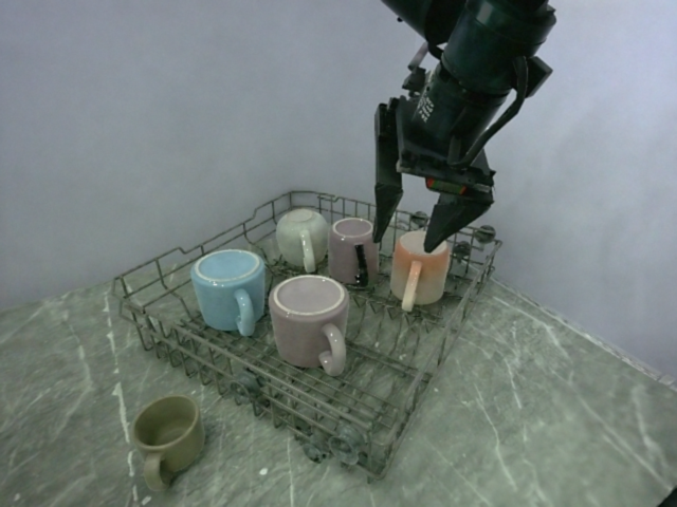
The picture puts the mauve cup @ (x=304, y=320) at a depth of forty-seven centimetres.
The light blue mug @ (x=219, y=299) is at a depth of fifty-four centimetres.
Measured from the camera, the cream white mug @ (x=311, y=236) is seventy centimetres away.
